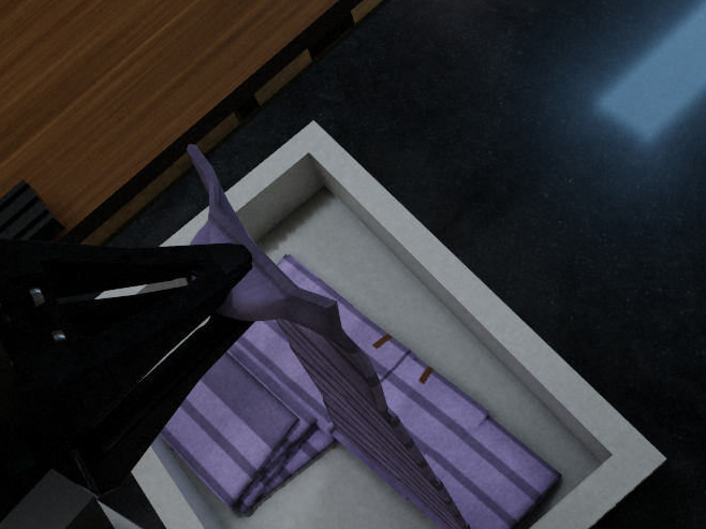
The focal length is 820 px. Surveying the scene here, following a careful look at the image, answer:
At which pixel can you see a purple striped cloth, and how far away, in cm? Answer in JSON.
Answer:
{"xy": [487, 483], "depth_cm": 56.8}

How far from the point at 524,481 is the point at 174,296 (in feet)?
1.28

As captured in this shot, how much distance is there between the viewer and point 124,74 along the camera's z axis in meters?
0.85

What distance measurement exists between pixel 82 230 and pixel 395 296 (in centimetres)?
32.9

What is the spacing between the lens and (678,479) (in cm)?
56.9

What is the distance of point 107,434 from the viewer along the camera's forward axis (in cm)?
23.5

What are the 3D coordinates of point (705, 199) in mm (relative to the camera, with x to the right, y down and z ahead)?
(268, -50, 647)

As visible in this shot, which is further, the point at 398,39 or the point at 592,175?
the point at 398,39

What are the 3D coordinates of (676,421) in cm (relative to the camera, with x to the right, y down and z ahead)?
(22.2, 10.8, 58.5)

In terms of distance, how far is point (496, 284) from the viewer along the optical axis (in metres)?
0.65

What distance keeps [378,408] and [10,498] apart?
0.445ft

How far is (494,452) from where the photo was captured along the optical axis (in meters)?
0.58

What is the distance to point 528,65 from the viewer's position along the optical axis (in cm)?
73.1

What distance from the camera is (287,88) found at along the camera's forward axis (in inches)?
30.67

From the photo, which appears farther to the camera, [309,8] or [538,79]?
[309,8]

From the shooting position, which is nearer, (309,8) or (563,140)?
(563,140)

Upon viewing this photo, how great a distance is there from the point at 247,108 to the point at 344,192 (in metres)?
1.04

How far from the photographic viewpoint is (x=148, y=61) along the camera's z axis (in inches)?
33.34
